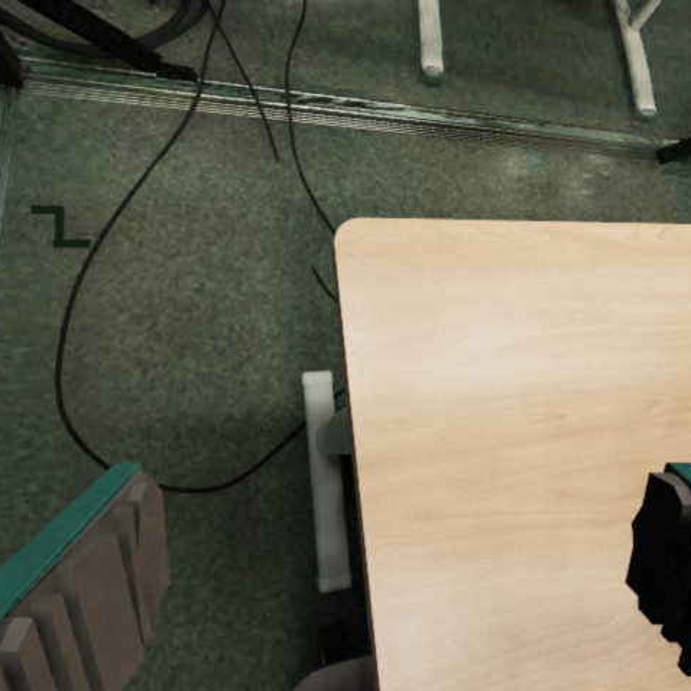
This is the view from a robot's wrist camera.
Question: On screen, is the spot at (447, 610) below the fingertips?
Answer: yes

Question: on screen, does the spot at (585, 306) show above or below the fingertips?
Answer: above

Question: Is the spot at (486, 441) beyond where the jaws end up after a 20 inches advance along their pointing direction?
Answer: no

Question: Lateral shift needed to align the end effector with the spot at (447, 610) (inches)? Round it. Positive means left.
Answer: -2

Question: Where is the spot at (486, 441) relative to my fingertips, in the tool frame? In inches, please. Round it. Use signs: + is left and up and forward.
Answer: -3, -5, 9

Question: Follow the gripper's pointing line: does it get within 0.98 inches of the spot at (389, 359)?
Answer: no

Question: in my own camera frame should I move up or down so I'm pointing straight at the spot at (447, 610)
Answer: down

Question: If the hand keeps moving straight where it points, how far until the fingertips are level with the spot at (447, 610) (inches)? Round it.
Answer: 7

